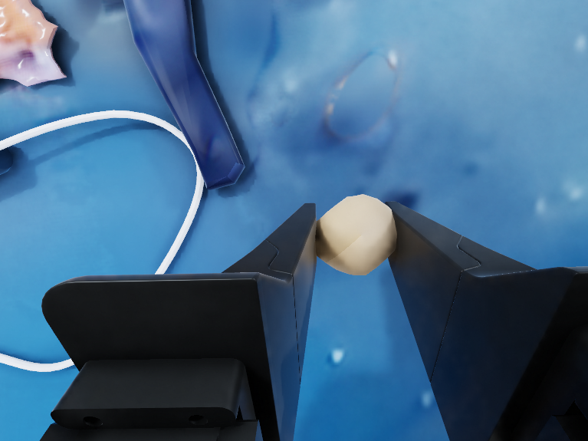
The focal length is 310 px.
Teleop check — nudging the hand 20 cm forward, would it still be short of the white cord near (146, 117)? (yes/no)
No.
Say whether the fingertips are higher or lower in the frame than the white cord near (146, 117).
Lower.
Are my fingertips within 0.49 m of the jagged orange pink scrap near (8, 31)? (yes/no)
Yes.
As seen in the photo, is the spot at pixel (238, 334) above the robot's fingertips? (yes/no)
No.
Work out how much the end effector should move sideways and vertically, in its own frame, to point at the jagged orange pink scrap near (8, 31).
Left 17.9 cm; up 5.9 cm.
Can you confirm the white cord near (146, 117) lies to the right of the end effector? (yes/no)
No.
